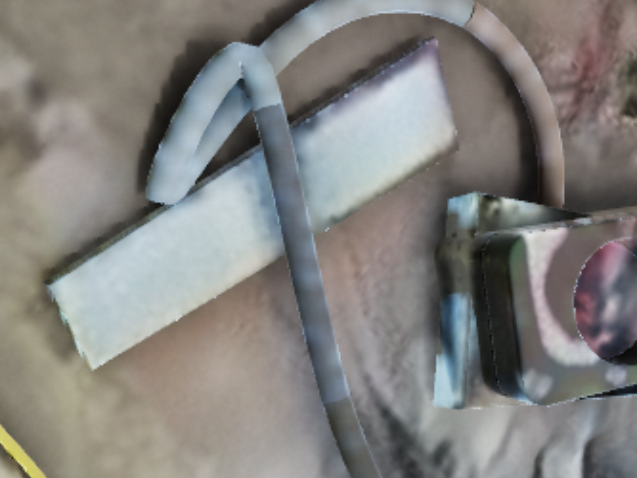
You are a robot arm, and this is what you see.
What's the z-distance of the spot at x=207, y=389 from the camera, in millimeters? 262 millimeters
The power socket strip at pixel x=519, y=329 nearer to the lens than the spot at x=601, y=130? yes
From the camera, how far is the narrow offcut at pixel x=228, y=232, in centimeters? 25.6 centimeters
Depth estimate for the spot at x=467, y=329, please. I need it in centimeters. 27.1 centimeters
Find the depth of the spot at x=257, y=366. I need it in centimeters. 26.8 centimeters
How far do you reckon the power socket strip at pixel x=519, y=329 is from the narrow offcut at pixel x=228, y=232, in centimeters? 8.5 centimeters
